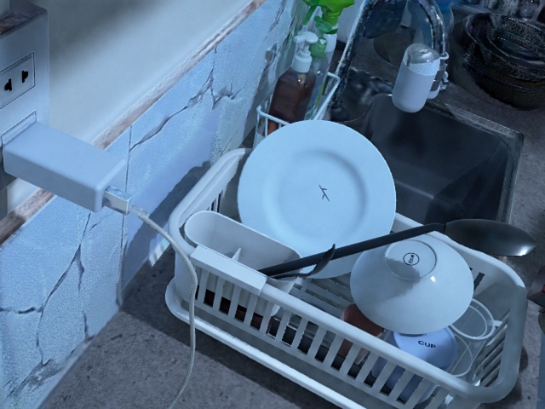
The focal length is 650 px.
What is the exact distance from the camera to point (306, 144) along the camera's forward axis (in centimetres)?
86.5

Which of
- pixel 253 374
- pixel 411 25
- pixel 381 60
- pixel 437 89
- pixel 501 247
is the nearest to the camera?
pixel 501 247

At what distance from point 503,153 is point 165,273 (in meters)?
0.816

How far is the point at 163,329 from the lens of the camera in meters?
0.854

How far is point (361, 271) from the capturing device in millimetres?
799

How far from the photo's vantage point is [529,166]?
1332mm

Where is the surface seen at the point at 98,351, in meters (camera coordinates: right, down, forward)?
(-0.218, 0.184, 0.810)

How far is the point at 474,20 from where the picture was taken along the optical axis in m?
1.566

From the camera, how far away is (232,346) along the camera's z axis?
31.57 inches

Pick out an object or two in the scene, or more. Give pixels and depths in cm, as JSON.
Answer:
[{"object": "tap fixture", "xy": [421, 62], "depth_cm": 106.3}, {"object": "white wire caddy", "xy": [259, 133], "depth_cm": 116.6}, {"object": "long serving spoon", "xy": [515, 239], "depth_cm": 63.6}, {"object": "white charger", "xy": [97, 185], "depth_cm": 42.7}, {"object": "white bowl", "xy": [433, 274], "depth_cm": 75.4}]

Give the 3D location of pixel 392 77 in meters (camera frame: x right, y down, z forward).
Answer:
(0.275, -0.289, 1.479)

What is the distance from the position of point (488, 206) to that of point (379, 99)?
33.2 centimetres

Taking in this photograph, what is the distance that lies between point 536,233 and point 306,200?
1.713 feet

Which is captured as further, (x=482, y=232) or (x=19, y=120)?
(x=482, y=232)

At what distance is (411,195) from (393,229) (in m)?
0.663

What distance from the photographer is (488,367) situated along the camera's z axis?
2.593 ft

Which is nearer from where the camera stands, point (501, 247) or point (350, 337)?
point (501, 247)

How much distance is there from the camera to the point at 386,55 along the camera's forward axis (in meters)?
1.502
